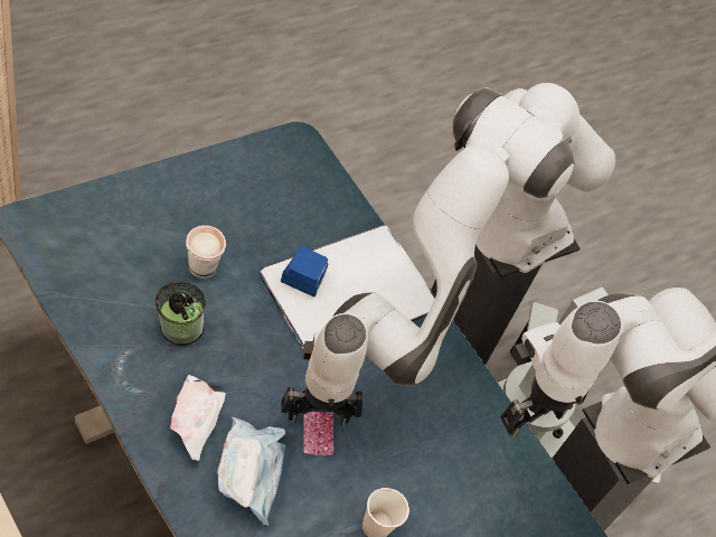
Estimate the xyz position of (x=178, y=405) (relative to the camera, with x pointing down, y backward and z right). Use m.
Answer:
(0.249, -2.268, -0.326)

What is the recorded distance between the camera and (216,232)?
2434 millimetres

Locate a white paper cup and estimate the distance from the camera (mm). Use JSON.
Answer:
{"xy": [198, 269], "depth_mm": 2438}

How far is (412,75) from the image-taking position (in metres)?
3.86

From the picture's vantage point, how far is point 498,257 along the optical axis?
2616mm

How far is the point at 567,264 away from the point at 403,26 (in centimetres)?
96.9

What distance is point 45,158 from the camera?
3434mm

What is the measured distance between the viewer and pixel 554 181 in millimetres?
2034

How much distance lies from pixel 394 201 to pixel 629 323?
5.823 ft

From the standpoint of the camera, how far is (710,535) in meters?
3.19

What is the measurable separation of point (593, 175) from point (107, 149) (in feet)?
5.36

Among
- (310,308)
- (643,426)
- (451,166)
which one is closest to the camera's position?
(451,166)

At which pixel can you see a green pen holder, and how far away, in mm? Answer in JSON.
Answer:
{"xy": [190, 333], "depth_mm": 2349}

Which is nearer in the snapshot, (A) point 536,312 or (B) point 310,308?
(B) point 310,308

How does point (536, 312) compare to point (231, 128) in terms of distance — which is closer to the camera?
point (536, 312)

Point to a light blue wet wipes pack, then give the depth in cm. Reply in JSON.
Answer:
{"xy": [257, 486], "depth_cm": 220.1}

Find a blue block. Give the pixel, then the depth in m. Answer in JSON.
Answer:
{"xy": [308, 271], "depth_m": 2.449}

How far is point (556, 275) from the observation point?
3542 mm

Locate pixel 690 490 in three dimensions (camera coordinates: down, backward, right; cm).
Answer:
(57.7, -324.5, 86.5)

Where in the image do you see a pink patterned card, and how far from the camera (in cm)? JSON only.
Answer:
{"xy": [321, 439], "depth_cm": 232.8}

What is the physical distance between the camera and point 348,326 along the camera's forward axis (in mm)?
2061

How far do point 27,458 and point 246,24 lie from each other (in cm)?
155.8
